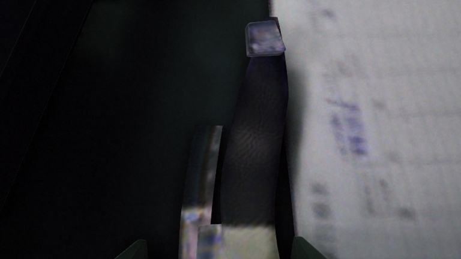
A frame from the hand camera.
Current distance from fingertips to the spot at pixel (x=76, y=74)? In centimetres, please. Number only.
10.9

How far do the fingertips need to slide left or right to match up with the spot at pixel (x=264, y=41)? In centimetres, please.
right 1.8

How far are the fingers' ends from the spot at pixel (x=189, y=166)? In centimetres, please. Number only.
3.6

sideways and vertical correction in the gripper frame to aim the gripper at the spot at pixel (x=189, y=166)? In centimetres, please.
left 1.3, up 2.0

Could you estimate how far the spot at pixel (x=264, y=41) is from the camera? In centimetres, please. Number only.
12.0

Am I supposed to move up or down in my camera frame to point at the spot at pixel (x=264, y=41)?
up

